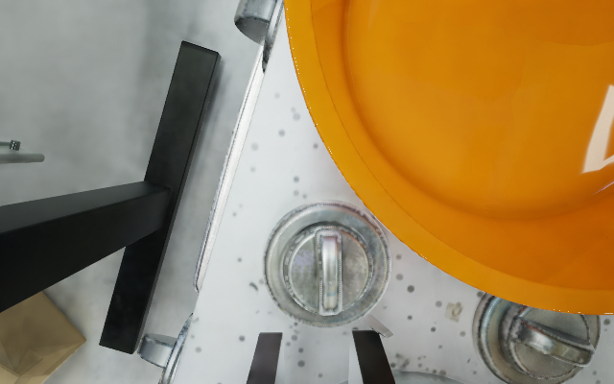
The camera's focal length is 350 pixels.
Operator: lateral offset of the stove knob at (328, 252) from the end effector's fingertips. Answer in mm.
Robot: Right by 5 mm.
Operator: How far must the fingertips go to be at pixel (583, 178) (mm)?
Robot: Roughly 114 mm.
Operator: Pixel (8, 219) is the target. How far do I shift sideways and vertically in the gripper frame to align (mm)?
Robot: Left by 265 mm, then down by 23 mm.
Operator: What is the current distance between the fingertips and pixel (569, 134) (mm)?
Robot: Roughly 115 mm.
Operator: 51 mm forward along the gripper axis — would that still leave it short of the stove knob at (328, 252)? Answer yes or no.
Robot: No.
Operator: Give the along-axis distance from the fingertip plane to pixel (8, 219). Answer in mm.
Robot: Roughly 214 mm.
